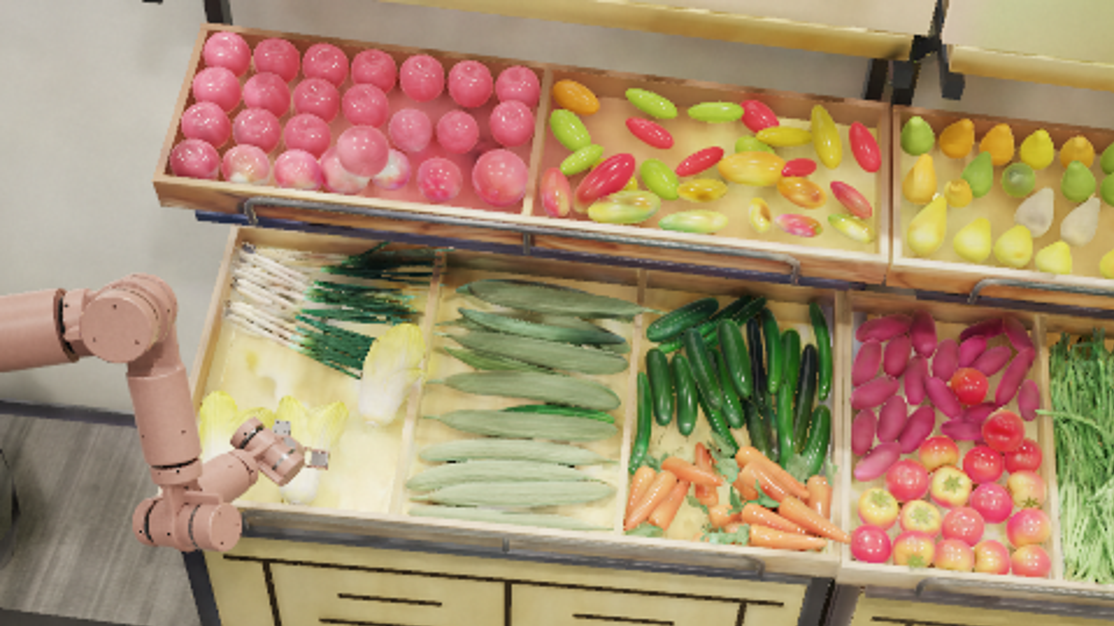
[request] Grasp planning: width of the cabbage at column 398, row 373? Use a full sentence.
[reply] The span of the cabbage at column 398, row 373 from edge to edge is 0.12 m.
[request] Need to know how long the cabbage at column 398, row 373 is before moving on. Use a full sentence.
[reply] The object referred to as the cabbage at column 398, row 373 is roughly 0.17 m long.
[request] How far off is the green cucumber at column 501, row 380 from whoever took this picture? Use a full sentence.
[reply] The estimated depth of the green cucumber at column 501, row 380 from the camera is 2.79 m.
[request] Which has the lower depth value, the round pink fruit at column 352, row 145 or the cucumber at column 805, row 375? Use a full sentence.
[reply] Comparing how far the round pink fruit at column 352, row 145 and the cucumber at column 805, row 375 are from the camera, the nearer is the round pink fruit.
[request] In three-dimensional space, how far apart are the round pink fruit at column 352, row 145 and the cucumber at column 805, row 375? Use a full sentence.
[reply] The segment joining the round pink fruit at column 352, row 145 and the cucumber at column 805, row 375 has a length of 0.96 m.
